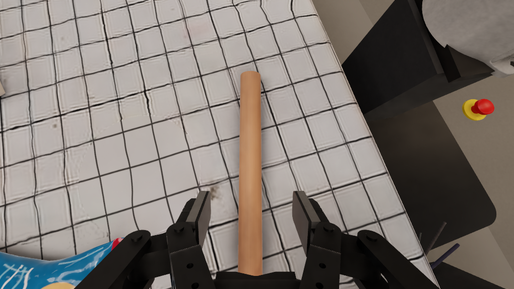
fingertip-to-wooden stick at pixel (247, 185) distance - 8.8 centimeters.
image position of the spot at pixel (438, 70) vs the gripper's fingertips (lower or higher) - Higher.
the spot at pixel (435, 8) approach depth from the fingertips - 17.6 centimeters.
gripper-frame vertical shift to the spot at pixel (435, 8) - Up 17.8 centimeters.
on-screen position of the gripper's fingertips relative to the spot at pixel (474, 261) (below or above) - Above.
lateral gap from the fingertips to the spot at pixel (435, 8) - Right 24.5 centimeters.
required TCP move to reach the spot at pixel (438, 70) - Right 25.8 centimeters, up 9.9 centimeters, forward 17.1 centimeters.
